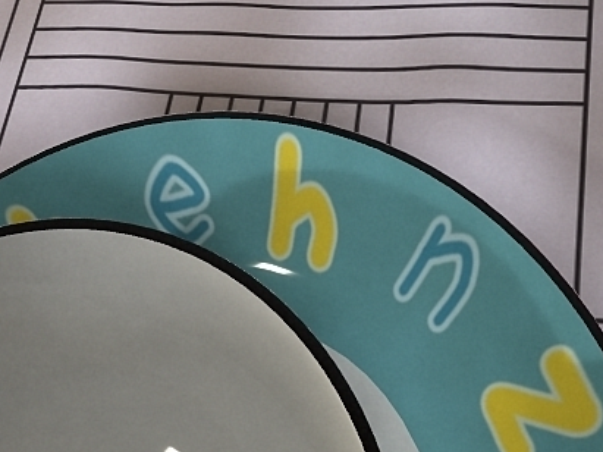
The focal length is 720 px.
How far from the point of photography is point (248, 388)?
14.4 centimetres

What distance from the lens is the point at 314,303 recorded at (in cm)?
17.3

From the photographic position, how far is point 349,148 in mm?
159

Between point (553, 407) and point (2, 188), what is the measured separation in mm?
135

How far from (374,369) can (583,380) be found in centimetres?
4.9

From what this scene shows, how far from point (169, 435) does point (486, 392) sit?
67mm

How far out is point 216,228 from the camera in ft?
0.591

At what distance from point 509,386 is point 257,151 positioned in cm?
7.7

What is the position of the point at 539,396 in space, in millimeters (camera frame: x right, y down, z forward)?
(48, 34, 142)

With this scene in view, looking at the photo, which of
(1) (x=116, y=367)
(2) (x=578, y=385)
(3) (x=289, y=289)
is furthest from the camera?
(3) (x=289, y=289)

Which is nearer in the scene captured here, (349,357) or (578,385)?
(578,385)

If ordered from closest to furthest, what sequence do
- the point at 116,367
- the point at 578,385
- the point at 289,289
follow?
the point at 578,385
the point at 116,367
the point at 289,289

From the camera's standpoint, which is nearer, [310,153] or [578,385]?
[578,385]

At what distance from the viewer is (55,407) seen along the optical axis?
157mm

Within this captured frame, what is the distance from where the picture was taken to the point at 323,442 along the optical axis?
132 mm

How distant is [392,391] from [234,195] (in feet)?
0.195

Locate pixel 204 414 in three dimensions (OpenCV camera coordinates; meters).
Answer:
(-0.020, 0.039, 0.151)

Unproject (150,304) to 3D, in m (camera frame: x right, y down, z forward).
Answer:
(-0.029, 0.015, 0.143)

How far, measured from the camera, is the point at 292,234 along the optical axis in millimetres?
174

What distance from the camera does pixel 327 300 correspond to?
172 mm

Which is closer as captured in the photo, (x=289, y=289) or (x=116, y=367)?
(x=116, y=367)

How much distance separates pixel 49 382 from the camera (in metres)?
0.155
